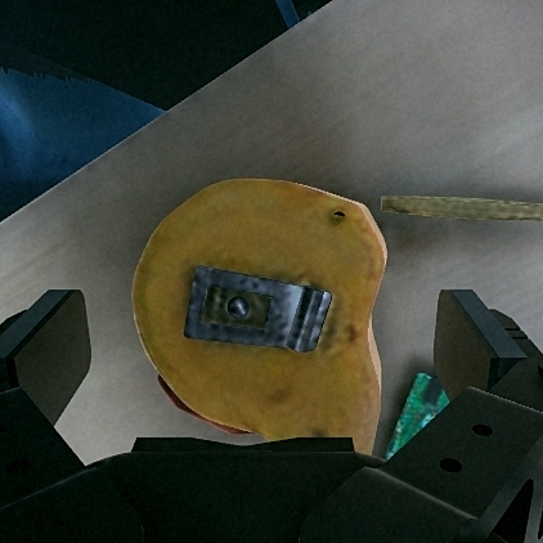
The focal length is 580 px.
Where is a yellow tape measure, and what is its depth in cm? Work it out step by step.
Pixel: (281, 279)
Opposite edges: (244, 434), (279, 180)
Apparent size = sqrt((279 - 244)^2 + (434 - 180)^2) = 256 px
Real size ≈ 6.6 cm
Distance = focal length * real size / apparent size = 580 * 6.6 / 256 = 15.0 cm
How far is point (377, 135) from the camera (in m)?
0.172
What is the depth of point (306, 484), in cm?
7.3
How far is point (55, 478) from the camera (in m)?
0.065
